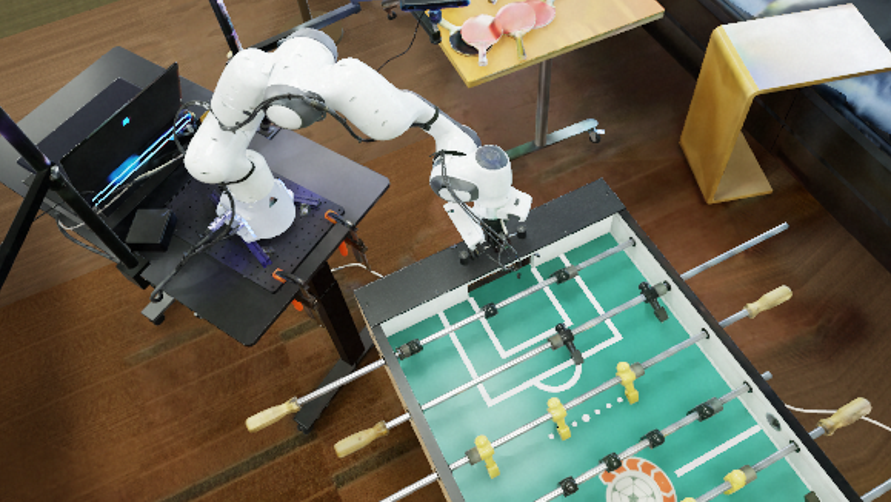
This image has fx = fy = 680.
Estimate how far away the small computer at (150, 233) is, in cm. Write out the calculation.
Real size ≈ 12.0 cm
Edge pixels: (144, 252), (158, 209)
Size in pixels = √((158 - 144)² + (252 - 209)²) = 45 px
Depth = focal length · real size / size in pixels = 680 · 12.0 / 45 = 181.3 cm
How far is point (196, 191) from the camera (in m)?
1.944
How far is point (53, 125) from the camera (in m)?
2.158
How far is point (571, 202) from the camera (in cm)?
180.6
